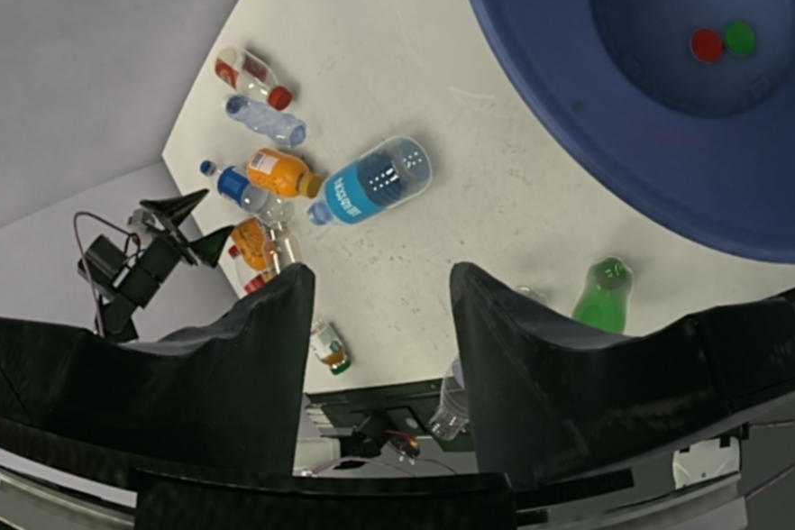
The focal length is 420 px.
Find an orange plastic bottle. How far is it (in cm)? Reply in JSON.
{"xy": [263, 166], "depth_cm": 60.9}
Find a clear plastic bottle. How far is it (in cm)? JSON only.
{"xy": [370, 196], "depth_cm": 48.5}
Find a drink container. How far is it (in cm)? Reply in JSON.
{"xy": [257, 72], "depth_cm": 56.0}
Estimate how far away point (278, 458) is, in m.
0.098
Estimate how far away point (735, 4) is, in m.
0.217
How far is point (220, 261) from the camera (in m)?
0.955
